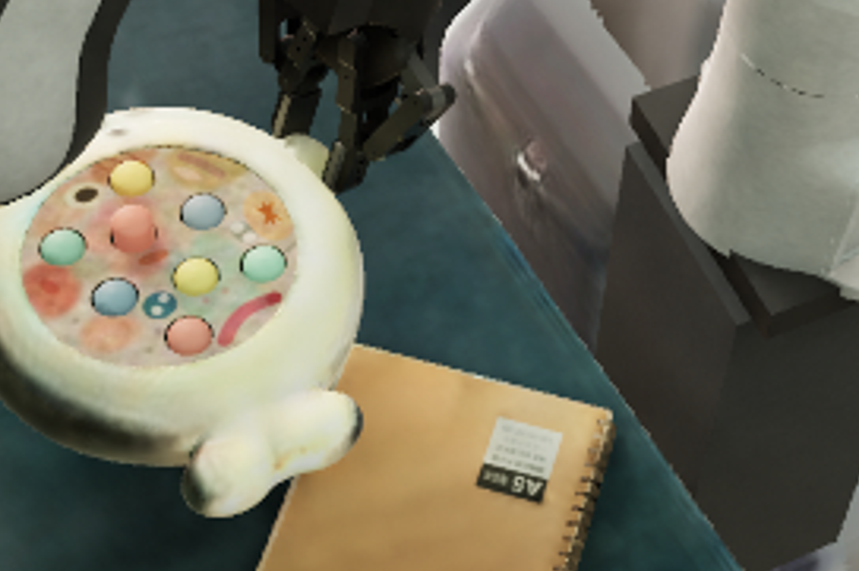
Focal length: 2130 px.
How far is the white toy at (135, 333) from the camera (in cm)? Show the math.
Actual span ~ 19.3 cm
Endpoints: (3, 402), (350, 222)
Span in the image = sqrt((350 - 3)**2 + (402 - 222)**2) = 391 px
Depth = focal length * actual span / span in the image = 2130 * 19.3 / 391 = 105.1 cm
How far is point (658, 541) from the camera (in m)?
1.114
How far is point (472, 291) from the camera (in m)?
1.200
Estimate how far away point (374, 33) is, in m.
1.089
